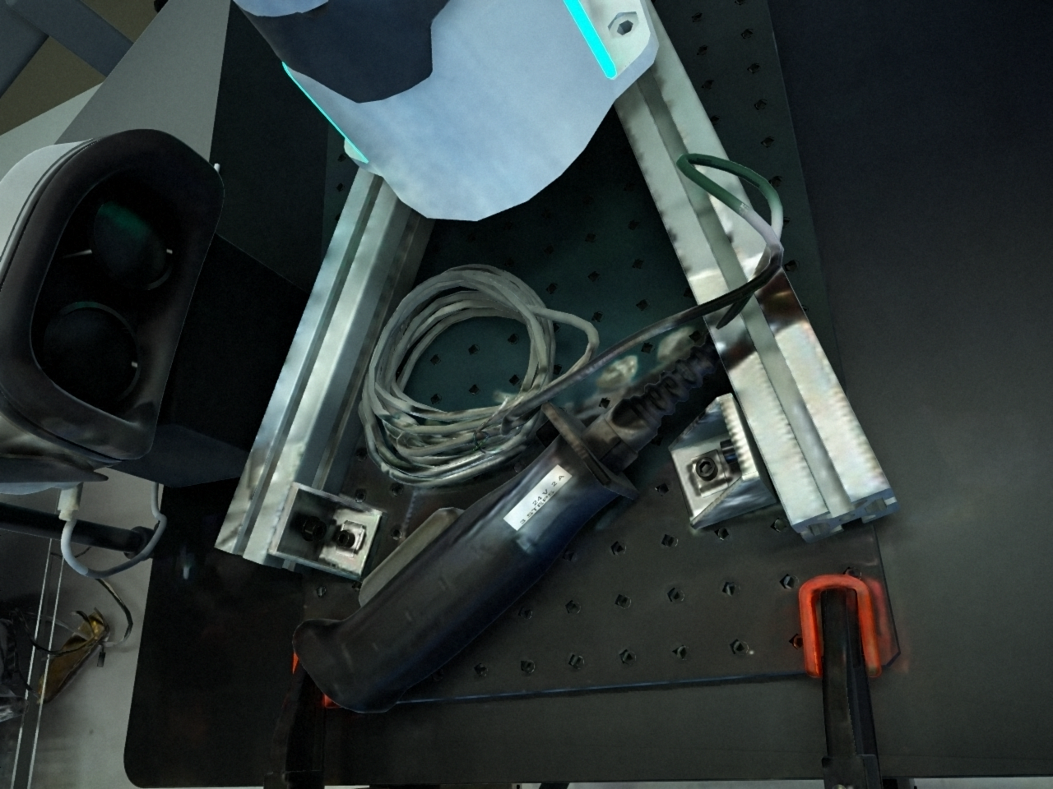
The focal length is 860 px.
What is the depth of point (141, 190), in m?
0.459
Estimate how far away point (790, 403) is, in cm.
36.6
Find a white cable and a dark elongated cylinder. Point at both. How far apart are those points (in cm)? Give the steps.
White cable: at (158, 515), depth ~ 55.5 cm
Dark elongated cylinder: at (454, 585), depth ~ 39.3 cm
Offset in the image plane ~ 20.6 cm
Depth offset = 55.5 - 39.3 = 16.2 cm
Straight-line distance = sqrt(offset in the image plane**2 + depth offset**2) = sqrt(20.6**2 + 16.2**2) = 26.2 cm
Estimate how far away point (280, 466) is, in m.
0.471
